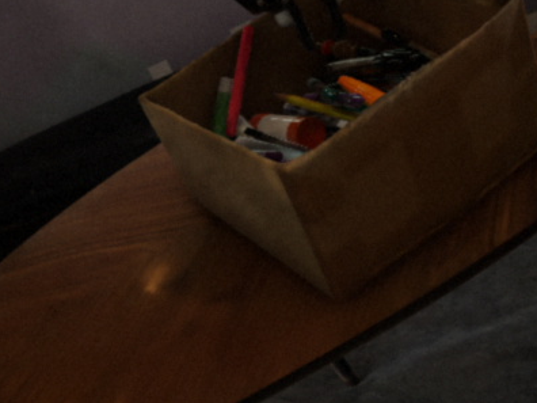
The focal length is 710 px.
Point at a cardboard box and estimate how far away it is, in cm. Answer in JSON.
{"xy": [479, 67], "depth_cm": 43.6}
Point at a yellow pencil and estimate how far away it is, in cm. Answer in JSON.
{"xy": [290, 98], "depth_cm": 55.7}
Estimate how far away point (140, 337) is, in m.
0.51
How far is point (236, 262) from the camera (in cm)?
53.2
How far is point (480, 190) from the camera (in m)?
0.47
